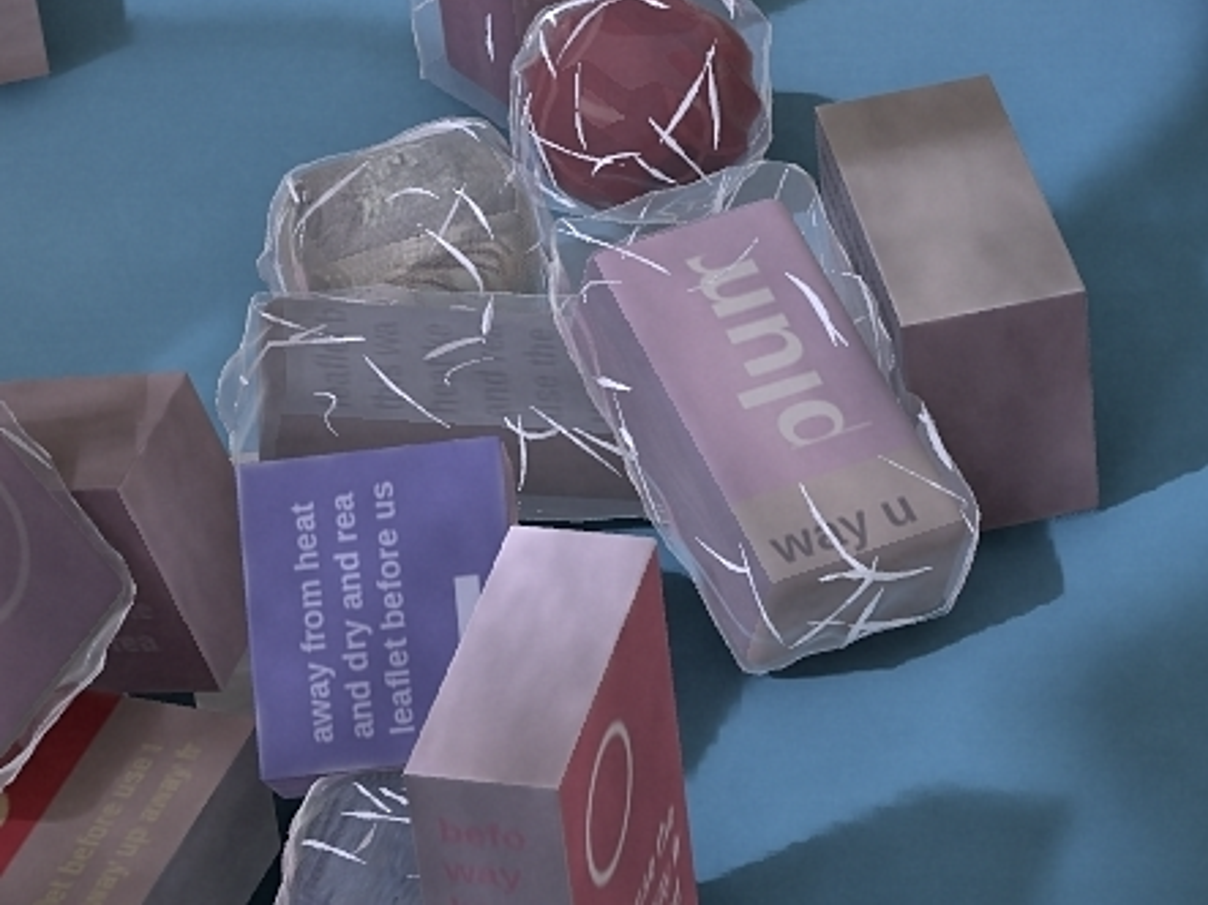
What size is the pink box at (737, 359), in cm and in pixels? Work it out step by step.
Physical size ≈ 7.2 cm
Edges: (653, 190), (874, 632)
Size in pixels = √((874 − 653)² + (632 − 190)²) = 494 px
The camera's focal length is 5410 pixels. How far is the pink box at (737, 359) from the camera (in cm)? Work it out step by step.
Depth = focal length × physical size ÷ size in pixels = 5410 × 7.2 ÷ 494 = 78.9 cm
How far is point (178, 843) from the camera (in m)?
0.701
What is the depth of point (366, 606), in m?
0.718
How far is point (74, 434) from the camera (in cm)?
73.3
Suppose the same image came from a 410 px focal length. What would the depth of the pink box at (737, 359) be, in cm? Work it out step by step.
Depth = focal length × physical size ÷ size in pixels = 410 × 7.2 ÷ 494 = 6.0 cm
